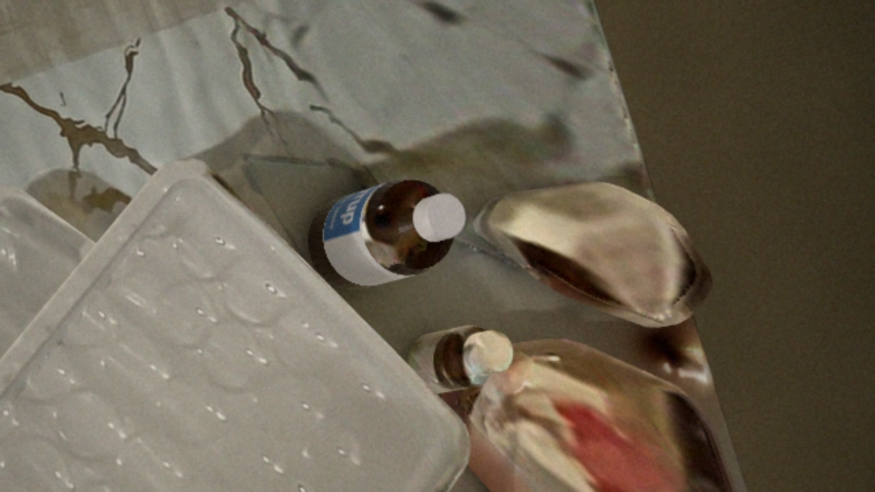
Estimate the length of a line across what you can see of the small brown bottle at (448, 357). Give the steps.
True size ≈ 4.3 cm
Opposite edges: (444, 330), (454, 390)
Apparent size = sqrt((454 - 444)^2 + (390 - 330)^2) = 61 px
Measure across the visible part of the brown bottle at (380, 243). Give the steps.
True size ≈ 6.4 cm
Opposite edges: (365, 190), (391, 281)
Apparent size = sqrt((391 - 365)^2 + (281 - 190)^2) = 95 px
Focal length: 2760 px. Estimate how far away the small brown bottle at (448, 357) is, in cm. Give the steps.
Distance from the camera = focal length * true size / apparent size = 2760 * 4.3 / 61 = 194.6 cm
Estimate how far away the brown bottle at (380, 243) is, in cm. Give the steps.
Distance from the camera = focal length * true size / apparent size = 2760 * 6.4 / 95 = 185.9 cm
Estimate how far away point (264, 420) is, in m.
1.76
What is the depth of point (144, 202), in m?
1.73
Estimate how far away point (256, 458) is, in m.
1.75
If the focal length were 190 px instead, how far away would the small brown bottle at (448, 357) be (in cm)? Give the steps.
Distance from the camera = focal length * true size / apparent size = 190 * 4.3 / 61 = 13.4 cm
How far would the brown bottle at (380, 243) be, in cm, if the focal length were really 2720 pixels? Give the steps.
Distance from the camera = focal length * true size / apparent size = 2720 * 6.4 / 95 = 183.2 cm
